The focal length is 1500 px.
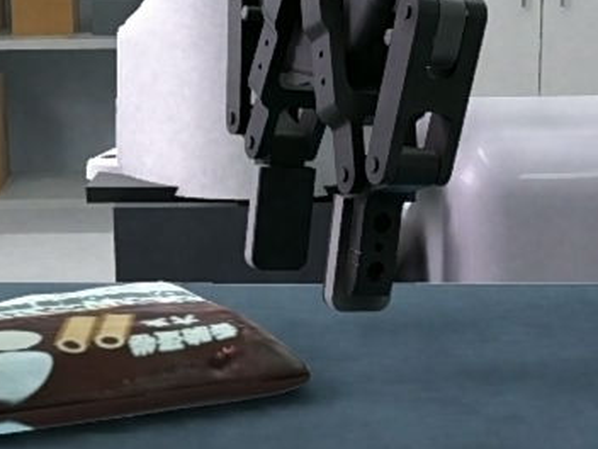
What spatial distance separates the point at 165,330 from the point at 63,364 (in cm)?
3.8

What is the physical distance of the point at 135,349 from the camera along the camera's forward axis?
45.5cm

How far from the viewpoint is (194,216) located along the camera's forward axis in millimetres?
769

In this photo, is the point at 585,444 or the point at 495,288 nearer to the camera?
the point at 585,444

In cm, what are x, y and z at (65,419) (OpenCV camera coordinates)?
(-6.8, 5.7, 43.7)

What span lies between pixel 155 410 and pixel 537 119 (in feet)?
1.442

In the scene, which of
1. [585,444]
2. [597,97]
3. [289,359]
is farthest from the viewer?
[597,97]

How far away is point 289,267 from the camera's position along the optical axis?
1.783ft

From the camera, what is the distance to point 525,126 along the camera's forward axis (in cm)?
81.2

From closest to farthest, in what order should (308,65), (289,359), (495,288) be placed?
(289,359) < (308,65) < (495,288)

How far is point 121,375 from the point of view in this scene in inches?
17.55

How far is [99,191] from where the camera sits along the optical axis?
777 mm

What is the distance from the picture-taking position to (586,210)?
764 millimetres

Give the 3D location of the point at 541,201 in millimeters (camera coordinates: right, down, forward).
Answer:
(122, -12, 762)

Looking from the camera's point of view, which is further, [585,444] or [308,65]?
[308,65]

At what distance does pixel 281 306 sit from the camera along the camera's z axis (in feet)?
1.872

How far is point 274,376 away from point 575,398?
9.3cm

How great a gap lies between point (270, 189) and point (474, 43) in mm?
113

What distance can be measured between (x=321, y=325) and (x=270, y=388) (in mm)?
87

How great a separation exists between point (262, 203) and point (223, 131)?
239 millimetres

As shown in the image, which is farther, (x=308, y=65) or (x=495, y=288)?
(x=495, y=288)

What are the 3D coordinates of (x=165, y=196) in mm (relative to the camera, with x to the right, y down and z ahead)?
(-69, -14, 777)

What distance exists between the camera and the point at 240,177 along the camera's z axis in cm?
76.6
